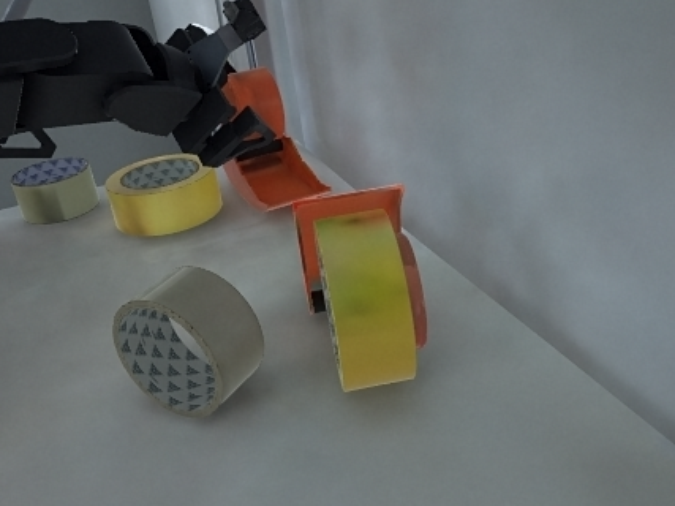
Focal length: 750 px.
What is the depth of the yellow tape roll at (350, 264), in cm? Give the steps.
True span ≈ 10.6 cm
Opposite edges: (351, 213), (382, 384)
Span in the image = √((382 - 351)² + (384 - 213)²) = 174 px
Depth = focal length × true span / span in the image = 750 × 10.6 / 174 = 45.7 cm
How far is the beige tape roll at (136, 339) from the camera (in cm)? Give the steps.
True span ≈ 8.3 cm
Opposite edges: (141, 292), (237, 388)
Span in the image = √((237 - 141)² + (388 - 292)²) = 136 px
Depth = focal length × true span / span in the image = 750 × 8.3 / 136 = 45.8 cm
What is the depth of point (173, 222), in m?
0.74
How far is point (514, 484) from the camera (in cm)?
40.4
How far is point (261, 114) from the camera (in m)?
0.73
